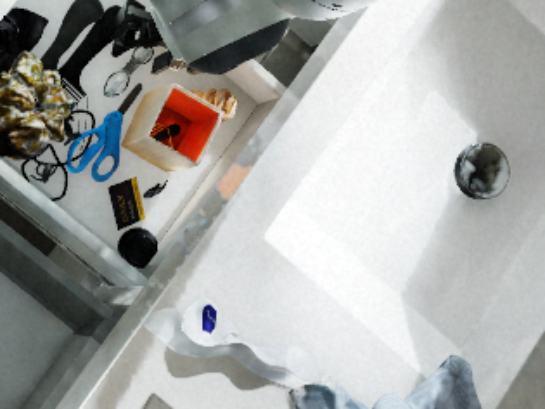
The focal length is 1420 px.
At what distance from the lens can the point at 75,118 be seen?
1.653m

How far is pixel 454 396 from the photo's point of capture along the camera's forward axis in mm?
1495

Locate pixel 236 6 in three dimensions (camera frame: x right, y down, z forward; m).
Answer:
(-0.034, -0.188, 1.350)

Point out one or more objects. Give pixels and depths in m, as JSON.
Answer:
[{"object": "translucent wavy strip", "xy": [184, 330], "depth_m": 1.400}, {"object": "dark grey comb", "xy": [82, 18], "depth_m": 1.654}]

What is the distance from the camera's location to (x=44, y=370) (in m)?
1.633

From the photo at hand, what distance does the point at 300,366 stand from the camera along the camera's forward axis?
146.4 centimetres

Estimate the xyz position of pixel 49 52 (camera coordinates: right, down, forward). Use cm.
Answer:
(-25.9, -17.6, 163.2)

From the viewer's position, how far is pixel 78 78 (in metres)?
1.647

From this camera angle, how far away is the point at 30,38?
1616 millimetres

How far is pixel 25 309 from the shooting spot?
1627 millimetres

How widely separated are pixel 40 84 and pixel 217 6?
32.4 centimetres

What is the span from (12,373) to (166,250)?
0.742ft

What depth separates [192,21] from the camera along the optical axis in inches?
53.13

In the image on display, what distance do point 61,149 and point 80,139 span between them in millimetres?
26
